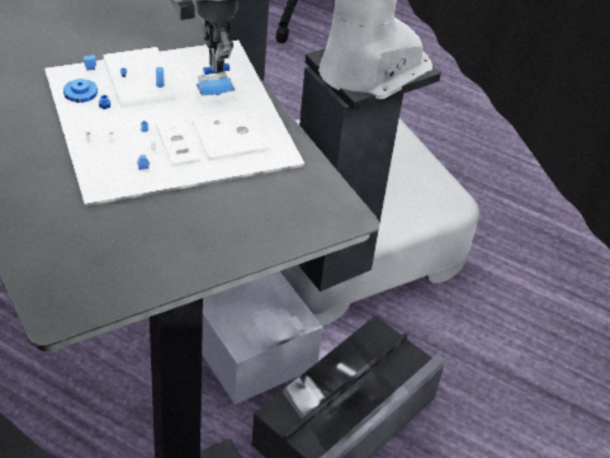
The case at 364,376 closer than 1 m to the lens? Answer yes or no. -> no
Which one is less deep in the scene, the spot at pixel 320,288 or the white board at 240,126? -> white board at 240,126
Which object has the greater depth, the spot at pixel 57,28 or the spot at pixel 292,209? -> spot at pixel 57,28
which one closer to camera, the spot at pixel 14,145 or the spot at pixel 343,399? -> spot at pixel 14,145
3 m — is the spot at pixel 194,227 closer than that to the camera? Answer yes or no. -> yes
